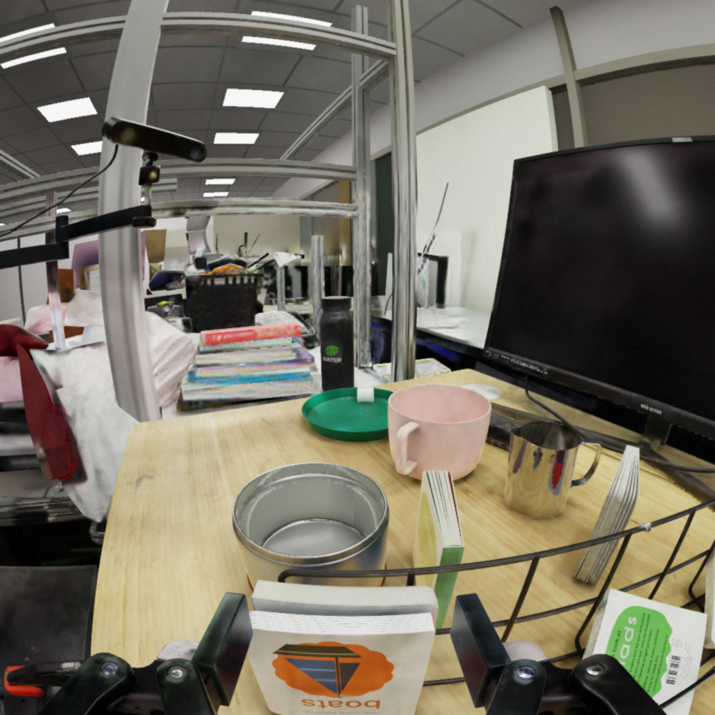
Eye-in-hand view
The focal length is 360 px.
closest to cam between the black rack at x=595, y=600 and the pink cup at x=445, y=412?
black rack

Does the silver metal pitcher at x=534, y=477 lie beyond 20 cm of the camera? Answer yes or no.
Yes

What distance separates the white book at x=622, y=489 from the camera? Measure in cm. A rough figure will do. Just the number.
20

How far is the spot at pixel x=321, y=626 from me, looking through this camera? Measure in cm. A rough figure will do. Just the number.
12

How far into the scene is the black bottle at x=332, y=308, counting from the camera? Measure in cm. A rough figure will do. Just the number.
79

Work out how far the spot at pixel x=208, y=497 is from the camera's viewpoint. Measure in cm. A rough figure will do. Just the number.
36

how far is it the black rack at x=595, y=600 to the white book at x=622, y=489
Measure in cm. A rough figure will do. Just the number.
9

distance camera the spot at pixel x=196, y=555
Measure in cm. A rough figure will do. Just the number.
27

